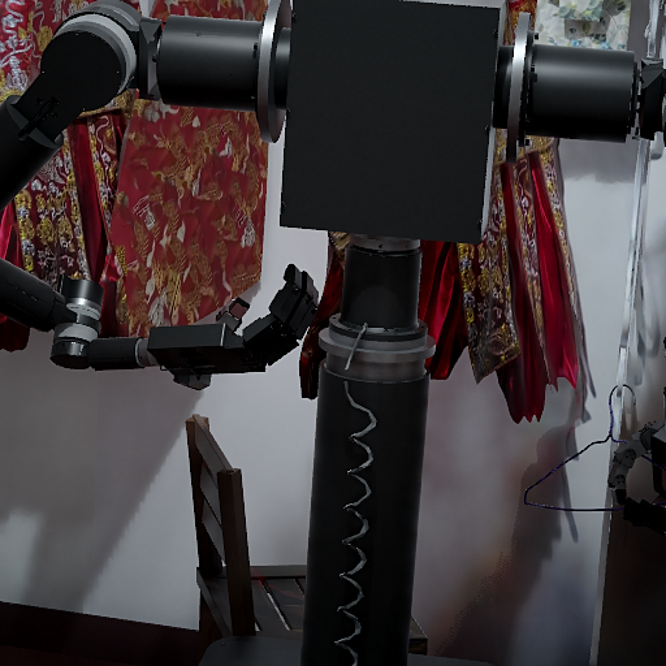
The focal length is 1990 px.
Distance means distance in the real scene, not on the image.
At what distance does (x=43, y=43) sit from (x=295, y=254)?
27.61 inches

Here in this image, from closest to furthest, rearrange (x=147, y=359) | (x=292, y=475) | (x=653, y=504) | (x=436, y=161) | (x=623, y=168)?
(x=436, y=161), (x=147, y=359), (x=653, y=504), (x=623, y=168), (x=292, y=475)

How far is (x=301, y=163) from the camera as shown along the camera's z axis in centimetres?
286.8

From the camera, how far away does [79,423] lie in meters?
4.117

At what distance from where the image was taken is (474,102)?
281.3 centimetres

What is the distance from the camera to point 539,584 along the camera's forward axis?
3990mm

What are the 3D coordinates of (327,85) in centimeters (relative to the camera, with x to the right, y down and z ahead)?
(-0.8, -35.3, 283.5)

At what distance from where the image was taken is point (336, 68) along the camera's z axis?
282.8 cm

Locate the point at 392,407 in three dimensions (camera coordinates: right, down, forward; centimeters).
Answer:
(8.8, 11.1, 295.0)

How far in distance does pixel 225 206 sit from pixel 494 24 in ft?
3.656

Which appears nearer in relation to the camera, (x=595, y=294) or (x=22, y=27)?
(x=22, y=27)

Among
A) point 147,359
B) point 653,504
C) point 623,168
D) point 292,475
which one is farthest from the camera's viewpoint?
point 292,475

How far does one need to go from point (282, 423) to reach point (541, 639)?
681 millimetres

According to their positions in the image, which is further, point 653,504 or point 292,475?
point 292,475

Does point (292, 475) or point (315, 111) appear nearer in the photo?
point (315, 111)

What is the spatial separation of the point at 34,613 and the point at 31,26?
138.4 cm

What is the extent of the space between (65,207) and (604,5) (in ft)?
3.390

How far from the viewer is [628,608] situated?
368.5 cm

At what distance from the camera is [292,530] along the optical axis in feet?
13.365

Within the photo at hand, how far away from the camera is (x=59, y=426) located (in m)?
4.129

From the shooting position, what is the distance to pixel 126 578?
4.177 metres

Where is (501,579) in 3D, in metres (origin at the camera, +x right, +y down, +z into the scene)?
(0.339, 0.496, 4.004)

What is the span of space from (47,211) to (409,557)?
0.996m
